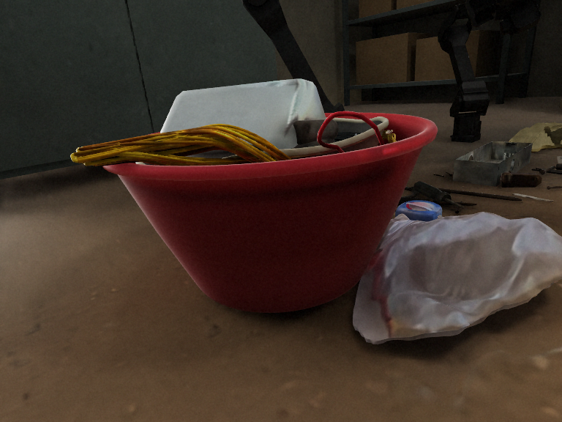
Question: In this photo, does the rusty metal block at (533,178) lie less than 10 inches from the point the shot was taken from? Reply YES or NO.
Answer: NO

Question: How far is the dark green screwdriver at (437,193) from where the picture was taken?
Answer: 23.4 inches

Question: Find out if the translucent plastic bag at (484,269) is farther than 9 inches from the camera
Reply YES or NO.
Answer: YES

